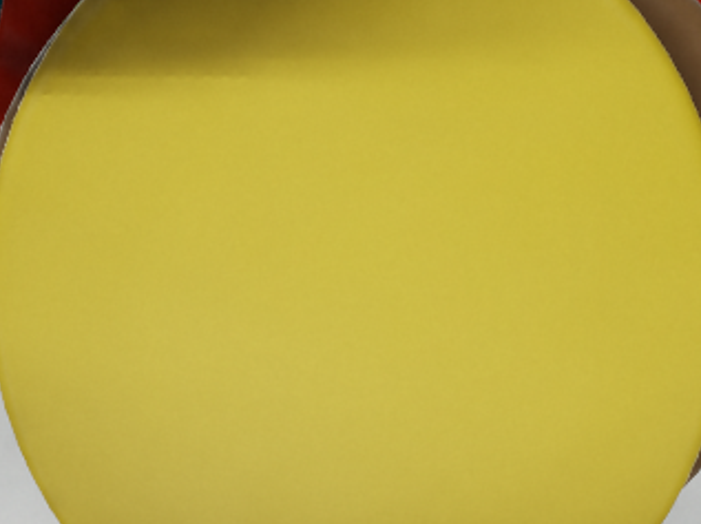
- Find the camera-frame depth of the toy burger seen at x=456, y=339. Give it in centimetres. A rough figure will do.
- roughly 9 cm
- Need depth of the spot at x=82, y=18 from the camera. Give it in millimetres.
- roughly 76 mm
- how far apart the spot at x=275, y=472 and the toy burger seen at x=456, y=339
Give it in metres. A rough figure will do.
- roughly 0.02 m
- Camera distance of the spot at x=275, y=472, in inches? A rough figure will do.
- roughly 4 in
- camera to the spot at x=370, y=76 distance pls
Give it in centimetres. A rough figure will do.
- roughly 8 cm
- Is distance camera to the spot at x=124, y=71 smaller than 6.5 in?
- yes
